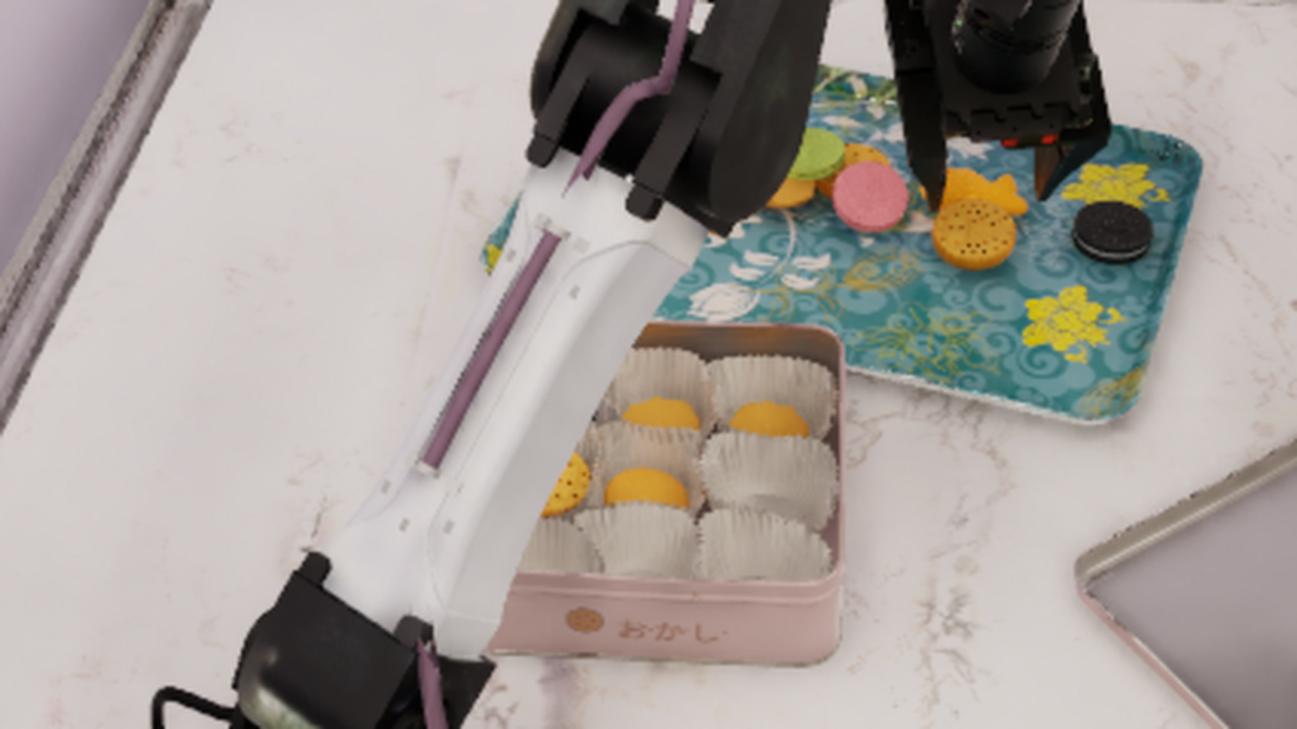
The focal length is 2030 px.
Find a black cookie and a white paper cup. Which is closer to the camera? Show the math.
Black cookie: at (1097, 230), depth ≈ 118.2 cm
White paper cup: at (813, 474), depth ≈ 103.2 cm
Comparison: 103.2 < 118.2
Closer: white paper cup
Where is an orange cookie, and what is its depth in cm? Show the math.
Location: (987, 224)
Edges: (934, 222), (1013, 248)
Span in the image = √((1013 − 934)² + (248 − 222)²) = 83 px
Physical span ≈ 4.8 cm
Depth = focal length × physical span / span in the image = 2030 × 4.8 / 83 = 117.4 cm
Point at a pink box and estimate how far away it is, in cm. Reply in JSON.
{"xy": [706, 608], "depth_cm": 94.1}
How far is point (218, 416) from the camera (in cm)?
108.5
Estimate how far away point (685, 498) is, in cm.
103.0
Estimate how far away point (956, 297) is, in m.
1.156
